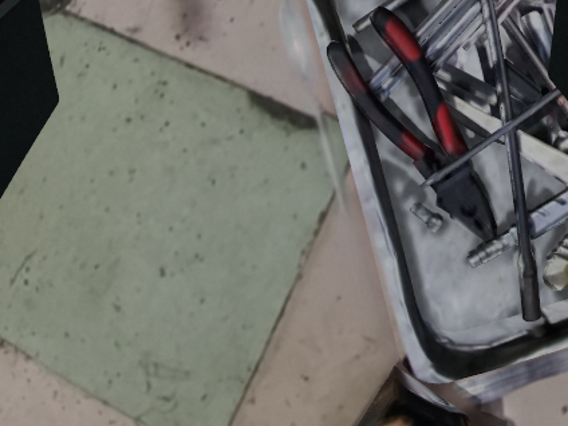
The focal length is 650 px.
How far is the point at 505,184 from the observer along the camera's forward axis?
0.454 meters

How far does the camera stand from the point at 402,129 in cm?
43.5

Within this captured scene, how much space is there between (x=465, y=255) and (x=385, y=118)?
12.1 centimetres

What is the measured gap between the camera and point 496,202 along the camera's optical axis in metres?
0.457

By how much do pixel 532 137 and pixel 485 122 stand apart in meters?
0.035

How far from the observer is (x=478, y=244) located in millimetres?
462

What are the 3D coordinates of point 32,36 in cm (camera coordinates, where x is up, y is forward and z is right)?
(2.5, 8.6, -3.7)

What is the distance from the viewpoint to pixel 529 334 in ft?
1.443

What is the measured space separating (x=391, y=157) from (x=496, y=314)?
143 mm

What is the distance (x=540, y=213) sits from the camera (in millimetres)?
437

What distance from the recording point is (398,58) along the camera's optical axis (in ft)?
1.373

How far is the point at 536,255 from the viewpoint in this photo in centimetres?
45.5

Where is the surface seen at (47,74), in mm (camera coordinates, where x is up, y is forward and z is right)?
(20, 93, -36)

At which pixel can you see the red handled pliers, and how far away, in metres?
(425, 165), 0.445 metres

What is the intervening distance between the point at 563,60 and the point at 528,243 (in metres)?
0.370
